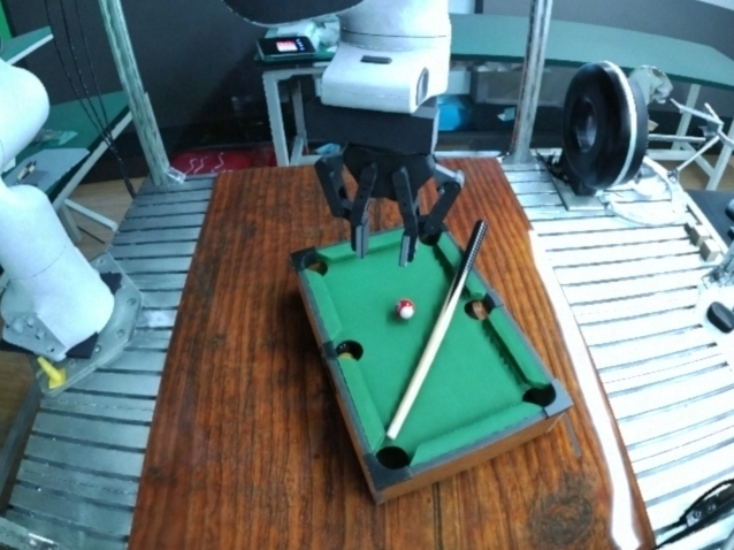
[request] The spot at (199, 289) vs the spot at (390, 371): is the first one farther from the camera?
[A] No
[B] Yes
[reply] B
[request] Looking at this photo, is the spot at (186, 527) or the spot at (703, 83) farther from where the picture was taken?
[A] the spot at (703, 83)
[B] the spot at (186, 527)
[reply] A
[request] Please tell me the depth of the spot at (243, 176) as seen from the camera.
[A] 891 millimeters
[B] 557 millimeters
[C] 1423 millimeters
[reply] A
[request] At what distance from the camera does the spot at (721, 318) appear?
[A] 293 millimeters
[B] 563 millimeters
[C] 152 millimeters
[reply] B
[request] The spot at (703, 83) and the spot at (199, 289): distance?
[A] 594 millimeters
[B] 3611 millimeters
[C] 1978 millimeters
[D] 1084 millimeters
[reply] C
[request] How much is the distance from the spot at (243, 176) to the spot at (390, 371)?
[A] 131 millimeters
[B] 274 millimeters
[C] 1205 millimeters
[D] 575 millimeters
[reply] D
